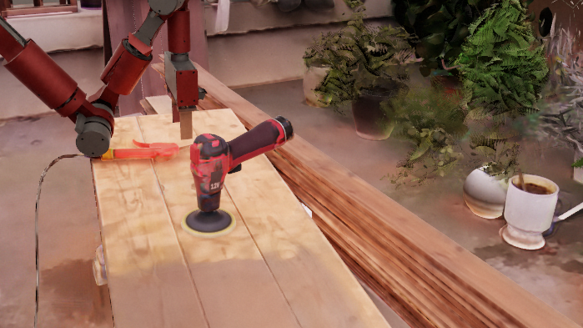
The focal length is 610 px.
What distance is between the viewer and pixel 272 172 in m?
1.300

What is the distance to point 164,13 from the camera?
3.710 feet

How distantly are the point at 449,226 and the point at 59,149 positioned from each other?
1.896 meters

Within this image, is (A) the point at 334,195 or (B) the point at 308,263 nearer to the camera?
(B) the point at 308,263

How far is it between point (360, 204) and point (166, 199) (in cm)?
40.4

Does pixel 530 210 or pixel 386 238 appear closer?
pixel 386 238

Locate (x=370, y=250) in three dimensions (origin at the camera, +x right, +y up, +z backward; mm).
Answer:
(161, -176, -1262)

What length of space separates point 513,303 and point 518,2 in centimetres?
156.3

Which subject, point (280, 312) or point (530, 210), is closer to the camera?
point (280, 312)

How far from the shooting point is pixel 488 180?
2.562 meters

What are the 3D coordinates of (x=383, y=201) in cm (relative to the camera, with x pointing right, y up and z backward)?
(19.3, -7.9, -130.8)

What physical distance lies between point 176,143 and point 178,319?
55.4cm

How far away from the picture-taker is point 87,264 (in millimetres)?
2191

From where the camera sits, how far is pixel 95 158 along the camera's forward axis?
1302mm

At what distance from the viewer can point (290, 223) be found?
3.682 feet

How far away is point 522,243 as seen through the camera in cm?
244.9

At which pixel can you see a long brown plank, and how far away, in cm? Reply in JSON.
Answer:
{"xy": [474, 278], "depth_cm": 108.1}

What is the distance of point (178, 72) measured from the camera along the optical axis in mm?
1192
